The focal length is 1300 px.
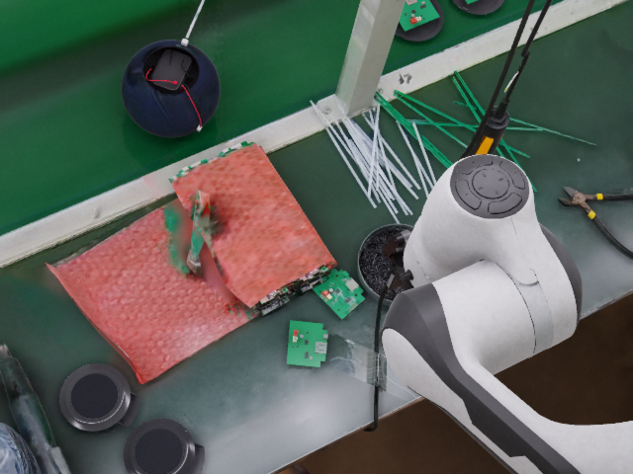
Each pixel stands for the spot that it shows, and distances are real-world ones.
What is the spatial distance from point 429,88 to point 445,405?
0.860 m

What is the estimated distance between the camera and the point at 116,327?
1.673m

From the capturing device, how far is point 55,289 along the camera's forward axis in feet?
5.541

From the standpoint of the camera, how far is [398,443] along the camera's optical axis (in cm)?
241.5

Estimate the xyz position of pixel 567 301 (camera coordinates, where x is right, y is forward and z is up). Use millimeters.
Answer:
(217, 1121, -56)

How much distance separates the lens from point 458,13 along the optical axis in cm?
193.5

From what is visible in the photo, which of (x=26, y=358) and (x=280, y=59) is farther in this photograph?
(x=280, y=59)

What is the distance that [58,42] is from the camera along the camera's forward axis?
183.7 cm

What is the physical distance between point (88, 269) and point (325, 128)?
0.387 m

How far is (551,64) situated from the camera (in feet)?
6.279

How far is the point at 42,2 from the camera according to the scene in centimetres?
185.9

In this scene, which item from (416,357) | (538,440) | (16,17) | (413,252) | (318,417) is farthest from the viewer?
(16,17)

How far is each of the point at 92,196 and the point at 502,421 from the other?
87.2 cm

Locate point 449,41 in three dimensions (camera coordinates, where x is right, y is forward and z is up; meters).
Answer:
(0.196, 1.913, 0.288)

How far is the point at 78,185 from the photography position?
69.09 inches

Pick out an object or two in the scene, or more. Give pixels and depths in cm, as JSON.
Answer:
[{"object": "black housing", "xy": [113, 401], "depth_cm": 162.2}, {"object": "green circuit board", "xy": [304, 340], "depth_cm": 169.4}, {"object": "red bubble wrap", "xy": [240, 255], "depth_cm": 168.7}, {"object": "dark blue round shell", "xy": [152, 94], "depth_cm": 170.0}]

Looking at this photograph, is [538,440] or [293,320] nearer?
[538,440]

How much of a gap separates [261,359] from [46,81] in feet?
1.647
